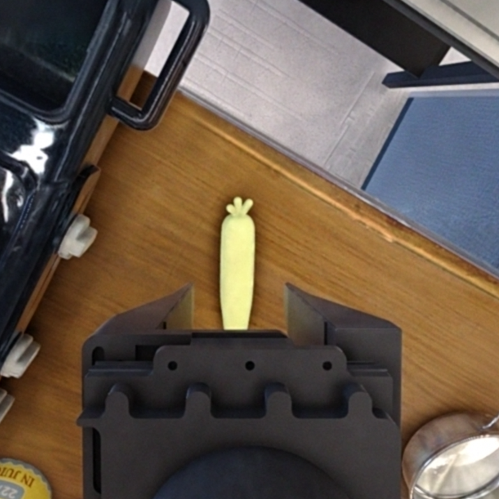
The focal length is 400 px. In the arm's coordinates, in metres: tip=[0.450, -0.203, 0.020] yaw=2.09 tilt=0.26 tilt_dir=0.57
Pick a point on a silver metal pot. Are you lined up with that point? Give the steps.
Silver metal pot: pixel (455, 464)
Spot straight below the gripper: (235, 258)
Offset right in the picture ≈ 0.172 m
Offset up in the picture ≈ -0.179 m
Picture right, in the arm's axes = (cos(yaw), sin(yaw)) = (cos(2.09), sin(2.09)) = (-0.496, 0.868)
Picture up, in the arm's axes = (-sin(yaw), cos(yaw)) = (-0.868, -0.496)
Move = offset right · picture right + offset up · picture up = 0.172 · (-0.496, 0.868) + (-0.179) · (-0.868, -0.496) = (0.070, 0.238) m
Goal = tip + move = (0.450, -0.203) + (0.070, 0.238) = (0.520, 0.035) m
Distance to move = √(0.070² + 0.238²) = 0.248 m
Lined up (within 0.02 m)? 0.248 ≥ 0.02, so no
